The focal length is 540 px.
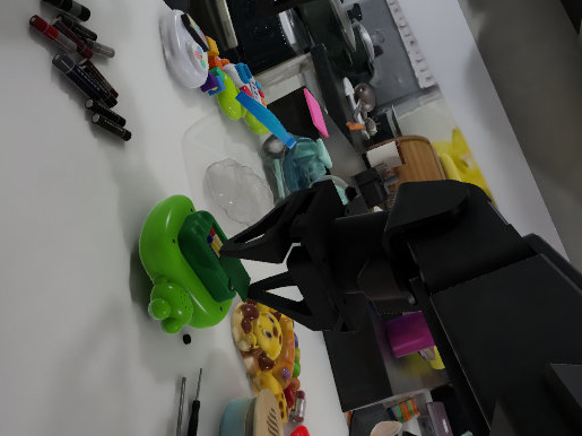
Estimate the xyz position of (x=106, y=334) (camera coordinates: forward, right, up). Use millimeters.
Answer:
(404, -138, -87)

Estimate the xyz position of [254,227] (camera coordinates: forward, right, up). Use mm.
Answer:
(430, -29, -8)

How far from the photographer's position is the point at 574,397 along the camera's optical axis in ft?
0.52

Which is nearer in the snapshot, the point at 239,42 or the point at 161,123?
the point at 161,123

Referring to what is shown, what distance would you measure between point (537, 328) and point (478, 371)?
3.2 cm

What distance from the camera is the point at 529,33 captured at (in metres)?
1.77

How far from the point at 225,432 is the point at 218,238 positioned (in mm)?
175

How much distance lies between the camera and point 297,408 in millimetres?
659

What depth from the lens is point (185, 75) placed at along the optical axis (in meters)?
0.67

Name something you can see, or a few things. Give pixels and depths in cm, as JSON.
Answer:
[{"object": "dark green battery cover", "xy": [242, 284], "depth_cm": 45.6}, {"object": "white music toy", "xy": [198, 53], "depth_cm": 68.3}, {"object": "black battery", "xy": [75, 26], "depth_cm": 48.8}, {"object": "green frog toy", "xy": [193, 266], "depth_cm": 47.1}]

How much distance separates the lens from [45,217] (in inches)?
15.23

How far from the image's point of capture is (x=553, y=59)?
5.634ft

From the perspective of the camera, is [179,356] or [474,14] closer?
[179,356]

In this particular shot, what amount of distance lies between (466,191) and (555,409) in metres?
0.19

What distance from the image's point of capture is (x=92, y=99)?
0.47 metres

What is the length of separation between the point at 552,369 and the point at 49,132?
0.39 meters

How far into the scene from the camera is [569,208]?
159.4 cm

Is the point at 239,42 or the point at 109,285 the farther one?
the point at 239,42
